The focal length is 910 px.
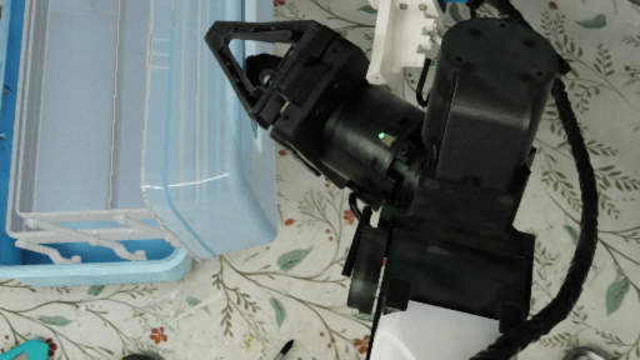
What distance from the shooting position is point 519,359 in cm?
71.0

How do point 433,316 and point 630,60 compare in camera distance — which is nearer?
point 433,316

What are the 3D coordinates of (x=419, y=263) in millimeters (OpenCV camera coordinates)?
(47, 39, 430)

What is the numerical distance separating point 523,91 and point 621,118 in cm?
39.7

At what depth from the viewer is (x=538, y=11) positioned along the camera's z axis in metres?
0.814

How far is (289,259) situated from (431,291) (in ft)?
1.103

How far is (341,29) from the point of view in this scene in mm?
814

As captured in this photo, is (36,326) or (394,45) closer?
(394,45)

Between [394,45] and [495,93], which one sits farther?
[394,45]

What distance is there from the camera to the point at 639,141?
30.26 inches

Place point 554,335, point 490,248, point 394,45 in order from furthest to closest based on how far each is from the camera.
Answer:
1. point 554,335
2. point 394,45
3. point 490,248

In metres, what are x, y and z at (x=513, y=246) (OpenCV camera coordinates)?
(0.099, 0.034, 0.464)

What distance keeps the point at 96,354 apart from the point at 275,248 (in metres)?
0.165

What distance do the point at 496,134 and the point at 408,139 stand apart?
9.2 cm

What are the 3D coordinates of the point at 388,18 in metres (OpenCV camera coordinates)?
(0.040, -0.094, 0.528)

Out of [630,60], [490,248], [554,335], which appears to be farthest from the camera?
[630,60]

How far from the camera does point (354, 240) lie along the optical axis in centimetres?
47.1

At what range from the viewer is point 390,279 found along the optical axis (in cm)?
41.9

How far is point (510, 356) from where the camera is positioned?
38.2 cm

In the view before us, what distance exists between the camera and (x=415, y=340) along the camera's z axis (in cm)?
39.2

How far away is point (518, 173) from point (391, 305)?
10.7cm

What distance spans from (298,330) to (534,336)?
0.348 meters

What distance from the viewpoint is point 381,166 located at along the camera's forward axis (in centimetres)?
49.8
